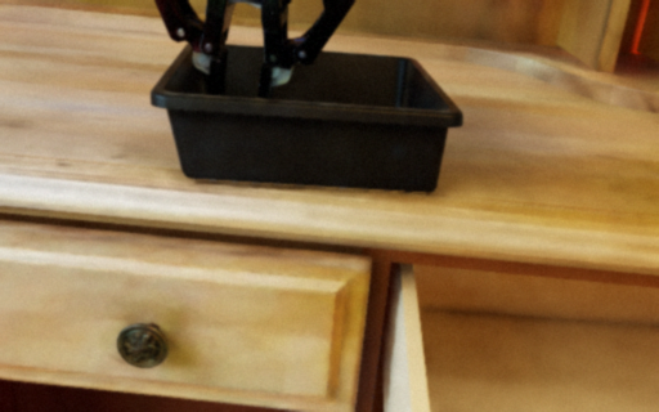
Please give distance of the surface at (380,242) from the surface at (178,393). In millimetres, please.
About 175 mm apart.
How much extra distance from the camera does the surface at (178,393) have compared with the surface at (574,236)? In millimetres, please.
The gap is 64 mm.
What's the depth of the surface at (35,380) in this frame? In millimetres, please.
I'd estimate 447 mm.
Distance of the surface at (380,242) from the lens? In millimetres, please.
Maybe 380 mm.
